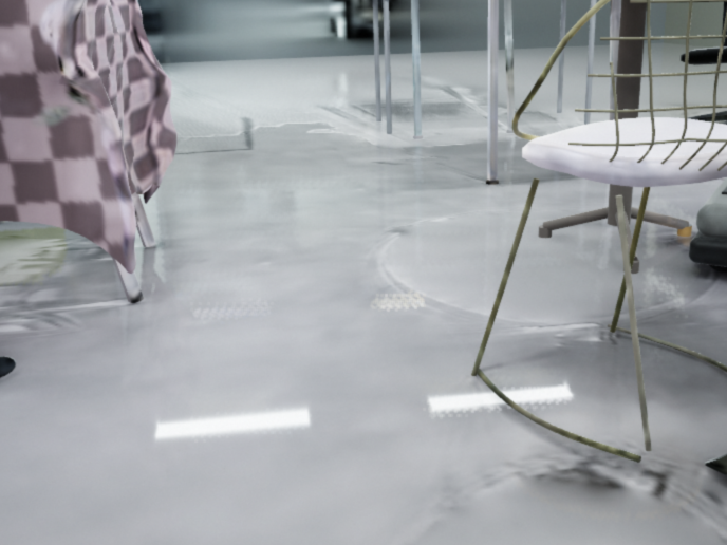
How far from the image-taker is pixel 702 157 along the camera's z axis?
1.238 metres

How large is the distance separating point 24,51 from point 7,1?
0.103 m

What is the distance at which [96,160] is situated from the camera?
1885mm

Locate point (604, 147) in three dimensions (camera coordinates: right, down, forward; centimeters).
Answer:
(36.8, -19.0, 126.4)

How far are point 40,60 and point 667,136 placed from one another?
1.284m

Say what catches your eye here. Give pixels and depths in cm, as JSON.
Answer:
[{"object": "wire chair", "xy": [585, 154], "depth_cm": 122.7}]

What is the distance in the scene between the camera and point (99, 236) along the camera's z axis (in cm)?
192.5

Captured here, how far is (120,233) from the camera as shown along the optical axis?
191.6cm

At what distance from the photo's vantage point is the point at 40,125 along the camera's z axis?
6.103ft

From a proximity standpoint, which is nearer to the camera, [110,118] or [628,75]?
[628,75]

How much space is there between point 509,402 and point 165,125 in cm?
152.2

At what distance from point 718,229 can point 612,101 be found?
1304 millimetres

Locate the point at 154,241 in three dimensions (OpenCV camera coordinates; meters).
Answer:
(-0.641, -0.095, 2.574)

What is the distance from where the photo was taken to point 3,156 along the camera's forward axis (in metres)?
1.874

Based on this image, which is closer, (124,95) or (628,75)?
(628,75)

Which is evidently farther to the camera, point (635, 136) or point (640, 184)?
point (635, 136)

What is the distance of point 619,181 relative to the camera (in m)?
1.200

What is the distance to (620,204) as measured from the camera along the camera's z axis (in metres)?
1.183
